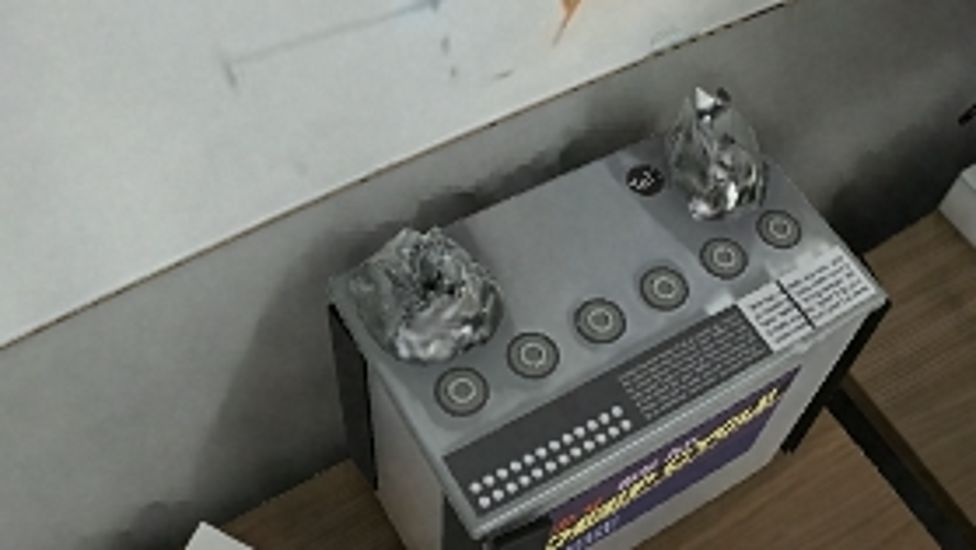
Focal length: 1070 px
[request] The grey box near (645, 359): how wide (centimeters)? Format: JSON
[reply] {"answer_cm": 28.2}
